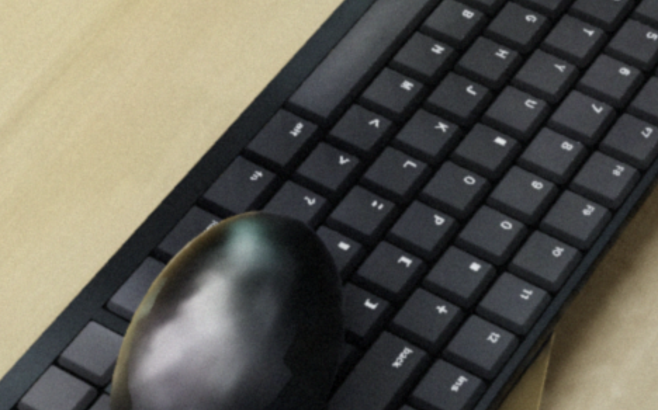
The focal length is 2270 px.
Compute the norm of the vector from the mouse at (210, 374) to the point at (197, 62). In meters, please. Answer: 0.23 meters or so.
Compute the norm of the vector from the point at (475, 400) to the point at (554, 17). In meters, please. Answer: 0.16 meters or so.
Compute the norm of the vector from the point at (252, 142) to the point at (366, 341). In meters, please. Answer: 0.09 meters or so.
